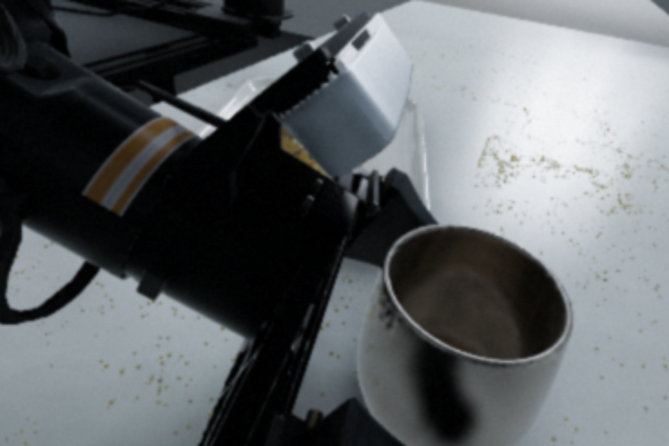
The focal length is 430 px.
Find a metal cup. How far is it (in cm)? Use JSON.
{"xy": [468, 298], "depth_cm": 19.8}
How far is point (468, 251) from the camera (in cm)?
18.5
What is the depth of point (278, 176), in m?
0.147
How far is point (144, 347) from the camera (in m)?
0.202
